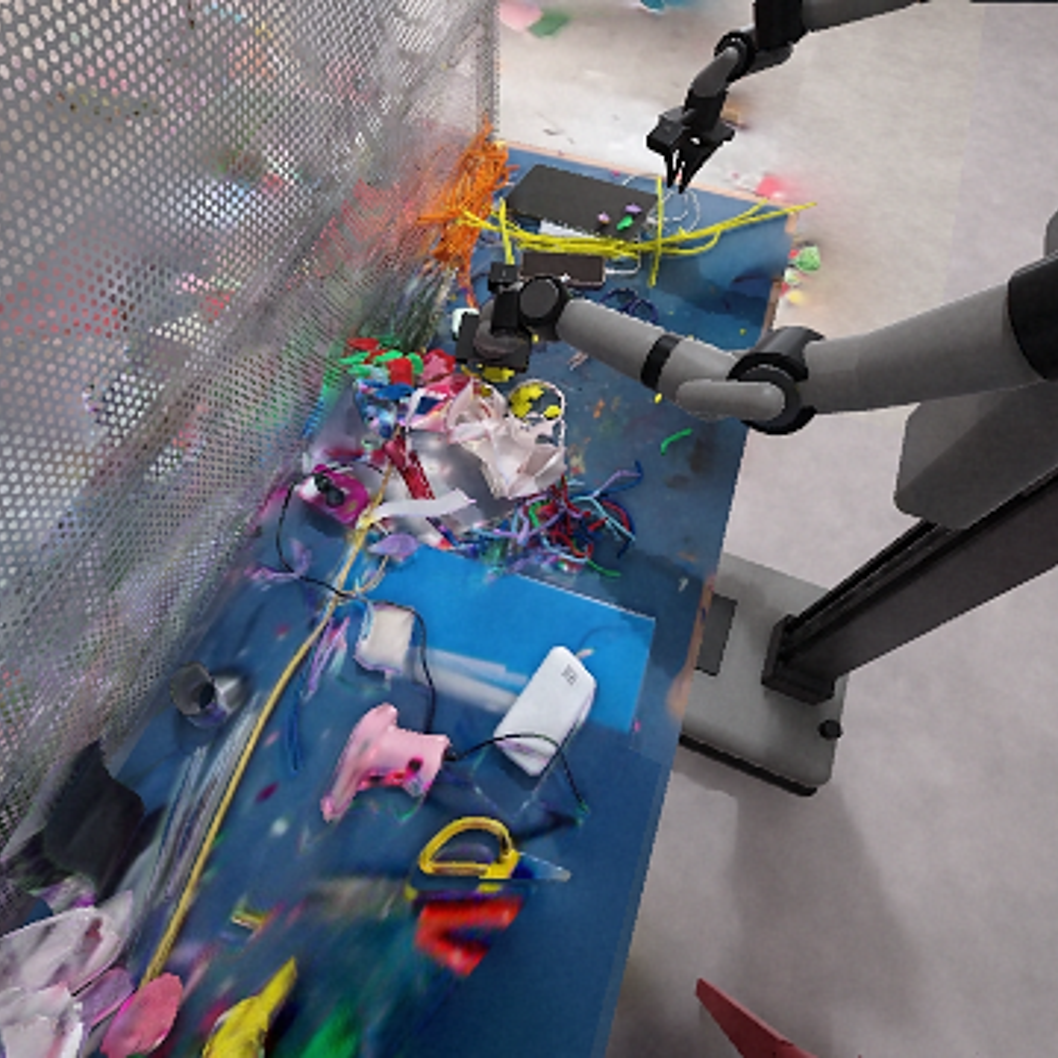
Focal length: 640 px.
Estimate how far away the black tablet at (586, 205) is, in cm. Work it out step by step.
Actual size: about 25.8 cm
Edge pixels: (514, 186), (646, 221)
Size in the image = sqrt((646 - 514)^2 + (221 - 186)^2) = 137 px
Depth = focal length * actual size / size in the image = 640 * 25.8 / 137 = 120.5 cm
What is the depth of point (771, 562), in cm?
179.9
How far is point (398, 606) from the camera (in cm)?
82.4
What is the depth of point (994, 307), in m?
0.459
